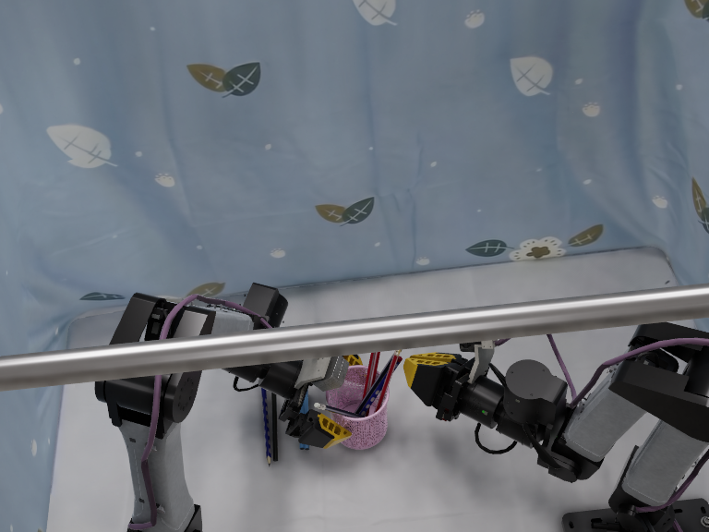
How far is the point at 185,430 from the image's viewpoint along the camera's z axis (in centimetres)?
139.0

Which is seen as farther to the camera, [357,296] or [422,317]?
[357,296]

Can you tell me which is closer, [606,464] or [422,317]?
[422,317]

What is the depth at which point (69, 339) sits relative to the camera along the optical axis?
4.917 feet

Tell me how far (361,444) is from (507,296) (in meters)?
0.356

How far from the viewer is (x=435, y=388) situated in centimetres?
123.3

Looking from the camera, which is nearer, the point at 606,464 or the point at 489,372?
the point at 606,464

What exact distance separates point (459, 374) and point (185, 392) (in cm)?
39.5

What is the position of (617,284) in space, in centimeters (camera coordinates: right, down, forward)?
(42.4, 3.1, 152.3)

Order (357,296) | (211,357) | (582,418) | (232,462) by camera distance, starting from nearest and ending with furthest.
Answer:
(211,357) → (582,418) → (232,462) → (357,296)

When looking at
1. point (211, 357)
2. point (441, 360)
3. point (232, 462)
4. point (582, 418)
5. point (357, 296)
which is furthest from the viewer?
point (357, 296)

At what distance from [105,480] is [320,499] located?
0.310 metres

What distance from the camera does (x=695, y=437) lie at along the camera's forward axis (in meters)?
0.966

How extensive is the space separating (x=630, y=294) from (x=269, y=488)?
0.892 m

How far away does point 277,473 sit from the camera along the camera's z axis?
1342 millimetres

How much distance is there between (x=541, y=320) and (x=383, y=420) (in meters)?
0.877

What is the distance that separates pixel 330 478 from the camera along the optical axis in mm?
1333

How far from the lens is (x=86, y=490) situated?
52.63 inches

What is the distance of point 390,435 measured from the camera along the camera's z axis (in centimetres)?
137.2

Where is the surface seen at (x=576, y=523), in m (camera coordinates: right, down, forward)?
(0.298, 0.345, 1.266)

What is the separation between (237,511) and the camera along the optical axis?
1309mm

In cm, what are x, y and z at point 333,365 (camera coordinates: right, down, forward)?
(-2.7, 13.1, 124.9)

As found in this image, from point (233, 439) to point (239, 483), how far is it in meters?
0.072
